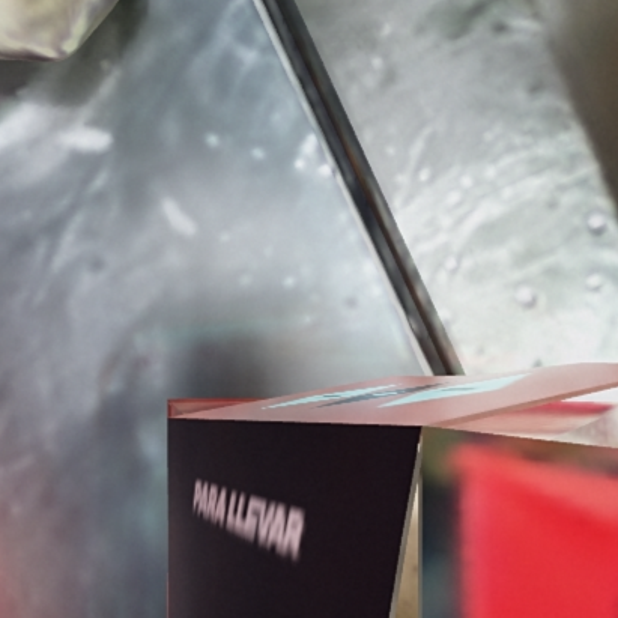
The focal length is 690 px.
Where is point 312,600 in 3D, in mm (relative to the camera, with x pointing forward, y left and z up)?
(75, 0, -33)

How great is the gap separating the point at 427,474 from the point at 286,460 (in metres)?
0.028

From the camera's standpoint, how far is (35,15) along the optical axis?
0.168m

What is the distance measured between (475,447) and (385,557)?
1.4 cm

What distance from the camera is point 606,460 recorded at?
0.245 ft

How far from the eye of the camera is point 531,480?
2.76 inches

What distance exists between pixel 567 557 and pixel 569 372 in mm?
34

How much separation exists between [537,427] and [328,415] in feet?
0.300

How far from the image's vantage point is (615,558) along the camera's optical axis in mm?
71

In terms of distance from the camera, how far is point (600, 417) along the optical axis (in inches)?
6.15

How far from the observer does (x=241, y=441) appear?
4.14 inches

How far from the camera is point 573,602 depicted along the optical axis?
68mm

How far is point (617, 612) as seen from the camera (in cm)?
6.9

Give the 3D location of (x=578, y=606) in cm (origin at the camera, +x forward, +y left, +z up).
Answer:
(6.8, -2.8, -3.1)

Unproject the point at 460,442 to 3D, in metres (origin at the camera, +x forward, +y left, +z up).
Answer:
(0.068, -0.015, -0.014)

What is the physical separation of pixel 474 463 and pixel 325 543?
0.020m

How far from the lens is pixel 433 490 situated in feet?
0.218

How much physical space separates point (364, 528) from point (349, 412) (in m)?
0.022
